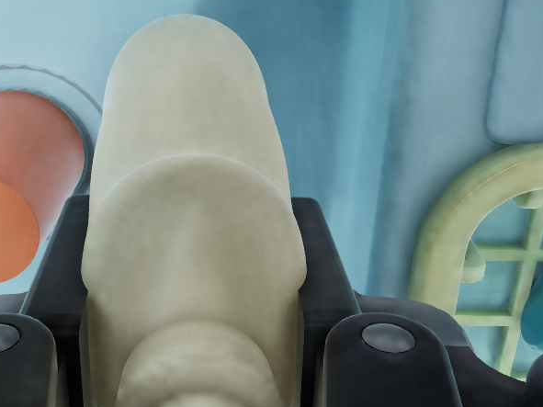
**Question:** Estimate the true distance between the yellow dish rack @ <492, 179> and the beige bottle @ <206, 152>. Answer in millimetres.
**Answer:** about 99 millimetres

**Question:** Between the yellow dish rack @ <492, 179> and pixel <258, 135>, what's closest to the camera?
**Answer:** pixel <258, 135>

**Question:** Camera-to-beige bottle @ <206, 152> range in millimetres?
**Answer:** about 97 millimetres

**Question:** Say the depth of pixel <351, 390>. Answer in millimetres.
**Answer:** about 71 millimetres

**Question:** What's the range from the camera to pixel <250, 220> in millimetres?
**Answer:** about 88 millimetres

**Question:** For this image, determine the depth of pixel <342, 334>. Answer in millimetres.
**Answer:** about 79 millimetres

